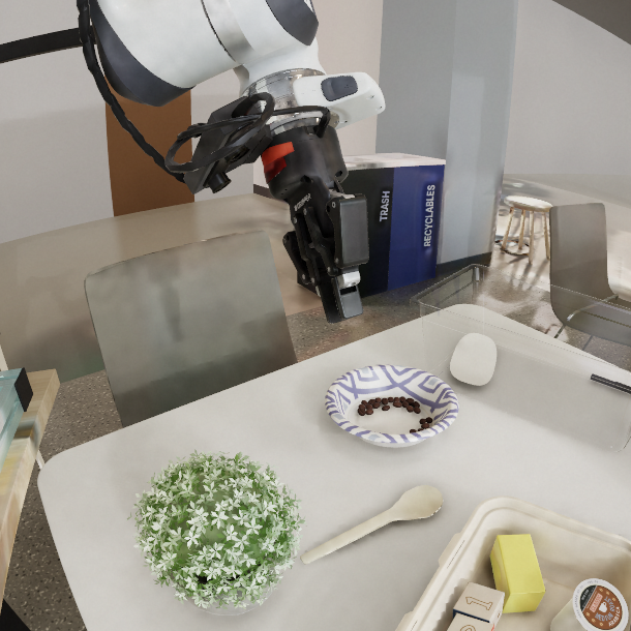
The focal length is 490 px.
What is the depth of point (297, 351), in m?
2.18
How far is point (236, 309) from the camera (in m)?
1.07
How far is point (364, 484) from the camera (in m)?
0.47
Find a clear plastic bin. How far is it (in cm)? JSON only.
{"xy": [473, 344], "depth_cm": 57.1}
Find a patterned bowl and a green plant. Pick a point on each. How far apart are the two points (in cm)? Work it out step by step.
Patterned bowl: at (397, 436), depth: about 48.3 cm
Green plant: at (208, 564), depth: about 27.8 cm
Gap across the image: about 13.9 cm
Depth gap = 48.3 - 27.8 = 20.5 cm
Total distance = sqrt(gap across the image^2 + depth gap^2) = sqrt(13.9^2 + 20.5^2) = 24.8 cm
